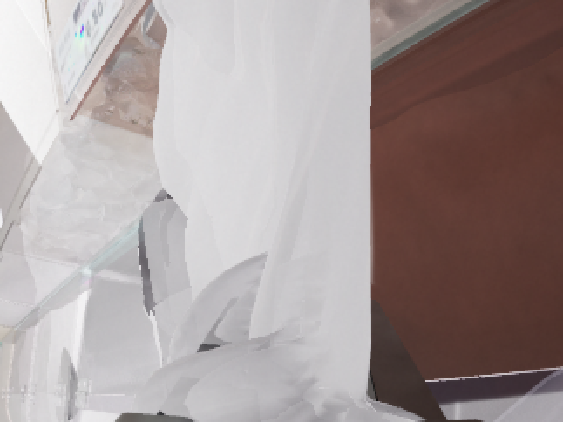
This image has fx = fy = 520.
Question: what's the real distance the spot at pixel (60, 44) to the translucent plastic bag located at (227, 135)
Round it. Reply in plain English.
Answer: I get 19 centimeters.

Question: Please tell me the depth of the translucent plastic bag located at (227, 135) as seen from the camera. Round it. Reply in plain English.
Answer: Roughly 18 centimeters.

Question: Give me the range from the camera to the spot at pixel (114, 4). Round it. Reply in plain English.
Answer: About 23 centimeters from the camera.

